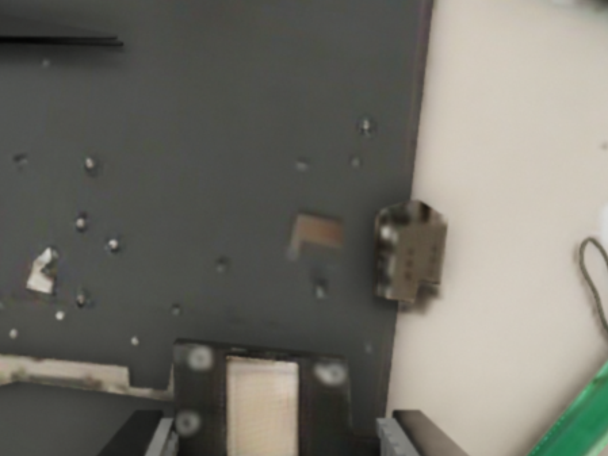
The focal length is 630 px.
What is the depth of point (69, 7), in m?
0.138
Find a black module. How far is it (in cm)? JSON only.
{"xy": [233, 401], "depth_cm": 10.0}
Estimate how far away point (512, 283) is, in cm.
14.0
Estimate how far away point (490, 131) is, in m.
0.139
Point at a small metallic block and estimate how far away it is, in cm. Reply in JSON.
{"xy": [396, 246], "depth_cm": 13.4}
